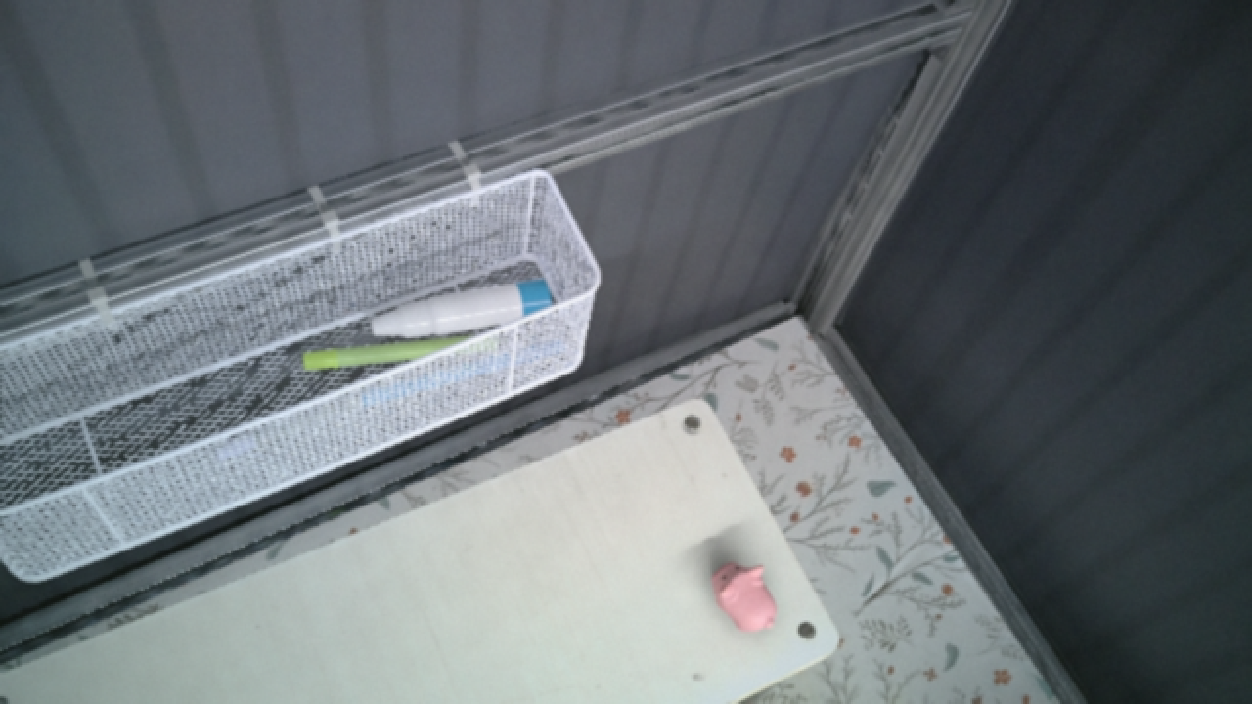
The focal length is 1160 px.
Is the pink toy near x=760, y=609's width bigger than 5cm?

nope

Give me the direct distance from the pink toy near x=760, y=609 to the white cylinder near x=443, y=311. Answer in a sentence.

The pink toy near x=760, y=609 and the white cylinder near x=443, y=311 sit about 28.7cm from each other.

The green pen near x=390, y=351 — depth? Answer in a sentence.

The camera sees the green pen near x=390, y=351 at a depth of 78.5cm.

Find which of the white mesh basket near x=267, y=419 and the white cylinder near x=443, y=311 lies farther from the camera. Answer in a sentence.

In this photo, of the white mesh basket near x=267, y=419 and the white cylinder near x=443, y=311, the more distant one is the white cylinder.

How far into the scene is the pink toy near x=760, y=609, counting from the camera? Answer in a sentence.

In camera coordinates, the pink toy near x=760, y=609 has a depth of 72.3cm.

